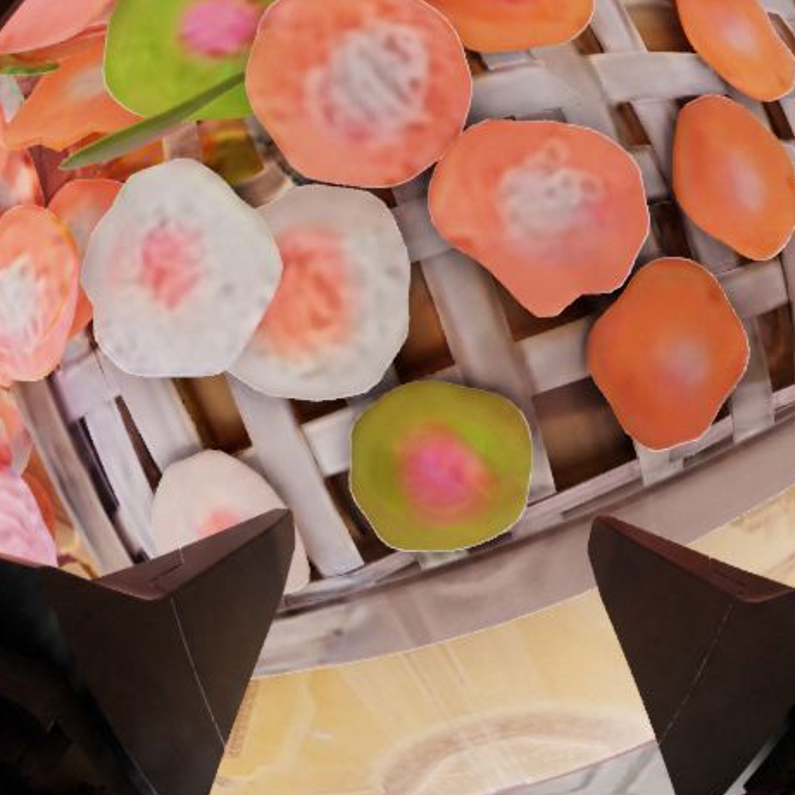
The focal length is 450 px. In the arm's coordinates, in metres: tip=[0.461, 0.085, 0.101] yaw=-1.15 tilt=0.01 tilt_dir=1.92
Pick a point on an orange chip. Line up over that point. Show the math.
Orange chip: pixel (682, 357)
Spot straight below the gripper: (440, 478)
Offset right in the picture ≈ 0.079 m
Offset up in the picture ≈ 0.045 m
Picture right, in the arm's axes = (cos(yaw), sin(yaw)) = (cos(-1.15), sin(-1.15)) = (0.408, -0.913)
Picture up, in the arm's axes = (-sin(yaw), cos(yaw)) = (0.913, 0.408)
Move = offset right × picture right + offset up × picture up = 0.079 × (0.408, -0.913) + 0.045 × (0.913, 0.408) = (0.073, -0.054) m
Target = tip + move = (0.461, 0.085) + (0.073, -0.054) = (0.534, 0.031) m
Distance to move = √(0.073² + (-0.054)²) = 0.091 m
Lined up before moving (within 0.02 m)? 0.091 ≥ 0.02, so no
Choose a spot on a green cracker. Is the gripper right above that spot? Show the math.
Green cracker: pixel (438, 437)
Spot straight below the gripper: (440, 478)
Offset right in the picture ≈ -0.001 m
Offset up in the picture ≈ 0.014 m
Picture right, in the arm's axes = (cos(yaw), sin(yaw)) = (cos(-1.15), sin(-1.15)) = (0.408, -0.913)
Picture up, in the arm's axes = (-sin(yaw), cos(yaw)) = (0.913, 0.408)
Move = offset right × picture right + offset up × picture up = -0.001 × (0.408, -0.913) + 0.014 × (0.913, 0.408) = (0.012, 0.007) m
Target = tip + move = (0.461, 0.085) + (0.012, 0.007) = (0.473, 0.092) m
Distance to move = √(0.012² + 0.007²) = 0.014 m
Lined up (within 0.02 m)? 0.014 < 0.02, so yes
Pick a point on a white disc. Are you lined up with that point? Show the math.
White disc: pixel (350, 294)
Spot straight below the gripper: (440, 478)
Offset right in the picture ≈ -0.028 m
Offset up in the picture ≈ 0.057 m
Picture right, in the arm's axes = (cos(yaw), sin(yaw)) = (cos(-1.15), sin(-1.15)) = (0.408, -0.913)
Picture up, in the arm's axes = (-sin(yaw), cos(yaw)) = (0.913, 0.408)
Move = offset right × picture right + offset up × picture up = -0.028 × (0.408, -0.913) + 0.057 × (0.913, 0.408) = (0.041, 0.049) m
Target = tip + move = (0.461, 0.085) + (0.041, 0.049) = (0.502, 0.134) m
Distance to move = √(0.041² + 0.049²) = 0.064 m
Lined up (within 0.02 m)? 0.064 ≥ 0.02, so no
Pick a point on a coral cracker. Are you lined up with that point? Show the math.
Coral cracker: pixel (23, 273)
Spot straight below the gripper: (440, 478)
Offset right in the picture ≈ -0.141 m
Offset up in the picture ≈ 0.073 m
Picture right, in the arm's axes = (cos(yaw), sin(yaw)) = (cos(-1.15), sin(-1.15)) = (0.408, -0.913)
Picture up, in the arm's axes = (-sin(yaw), cos(yaw)) = (0.913, 0.408)
Move = offset right × picture right + offset up × picture up = -0.141 × (0.408, -0.913) + 0.073 × (0.913, 0.408) = (0.009, 0.159) m
Target = tip + move = (0.461, 0.085) + (0.009, 0.159) = (0.470, 0.244) m
Distance to move = √(0.009² + 0.159²) = 0.159 m
Lined up (within 0.02 m)? 0.159 ≥ 0.02, so no
